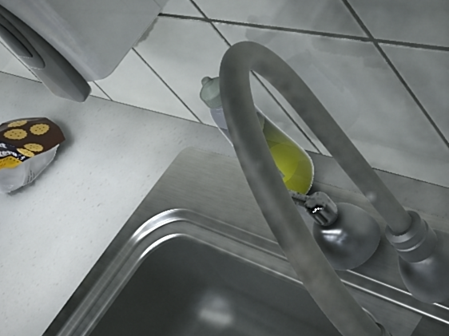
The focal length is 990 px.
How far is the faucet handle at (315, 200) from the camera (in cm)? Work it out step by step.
Physical size ≈ 2.2 cm
Endpoints: (306, 211), (322, 192)
Size in the image = √((322 - 306)² + (211 - 192)²) = 25 px
Depth = focal length × physical size / size in the image = 990 × 2.2 / 25 = 87.1 cm
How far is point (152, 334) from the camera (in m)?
1.099
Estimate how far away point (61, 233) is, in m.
1.192
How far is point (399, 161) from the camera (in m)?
0.878
